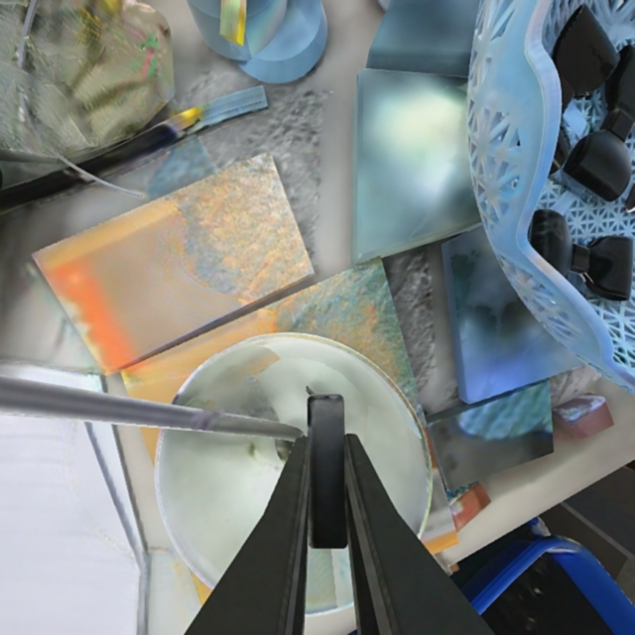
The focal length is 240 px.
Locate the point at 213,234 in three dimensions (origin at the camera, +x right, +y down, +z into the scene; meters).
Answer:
(-0.062, -0.050, 0.146)

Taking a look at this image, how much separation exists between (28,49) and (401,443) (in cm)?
25.6

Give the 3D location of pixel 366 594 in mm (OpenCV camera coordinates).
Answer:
(13, 75, 66)

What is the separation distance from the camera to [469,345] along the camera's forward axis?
14.9 cm

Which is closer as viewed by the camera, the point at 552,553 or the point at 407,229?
the point at 407,229

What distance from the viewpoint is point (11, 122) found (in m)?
0.133

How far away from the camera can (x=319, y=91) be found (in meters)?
0.155

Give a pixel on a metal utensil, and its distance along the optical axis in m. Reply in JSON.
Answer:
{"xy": [29, 400], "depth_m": 0.064}

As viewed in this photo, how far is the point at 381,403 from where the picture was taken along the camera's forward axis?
121mm

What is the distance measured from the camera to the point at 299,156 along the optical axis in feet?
0.512

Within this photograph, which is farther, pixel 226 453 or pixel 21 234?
pixel 21 234

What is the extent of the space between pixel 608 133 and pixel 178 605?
0.380 meters

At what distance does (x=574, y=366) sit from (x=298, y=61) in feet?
0.815

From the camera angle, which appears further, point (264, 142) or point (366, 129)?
point (264, 142)

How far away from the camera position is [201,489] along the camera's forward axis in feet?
0.360

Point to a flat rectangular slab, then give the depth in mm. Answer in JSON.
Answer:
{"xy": [470, 445], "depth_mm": 152}

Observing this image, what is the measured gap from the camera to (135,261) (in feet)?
0.480

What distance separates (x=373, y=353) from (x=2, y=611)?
288 millimetres

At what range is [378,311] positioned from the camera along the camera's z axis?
144mm
